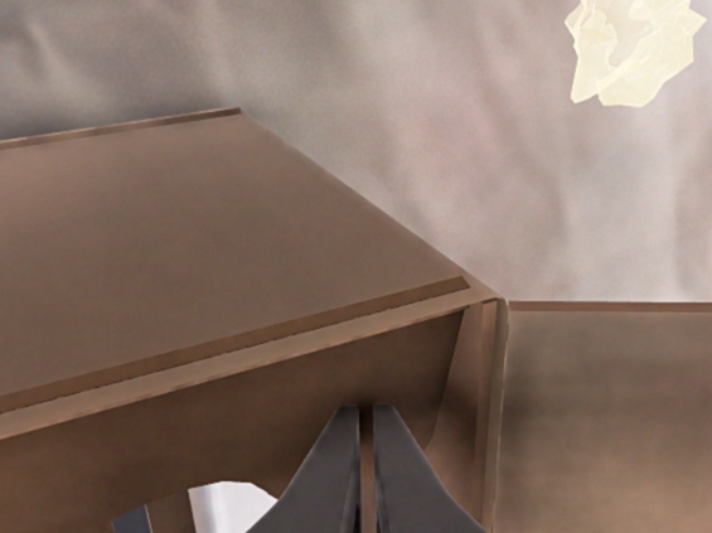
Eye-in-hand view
(1) How far from the camera would you say pixel (372,263) is (millimeters)?
Solution: 114 mm
(2) What's the depth of pixel (127,393) in this frame (millimeters)?
Solution: 85 mm
(3) If you stretched a string from pixel (266,320) straight to pixel (580,373), how long would it be (millimeters)?
Solution: 47 mm
(4) nearer the camera? pixel (228,218) or pixel (508,400)
Solution: pixel (508,400)
(5) the depth at pixel (266,320) (millimeters)?
Solution: 99 mm
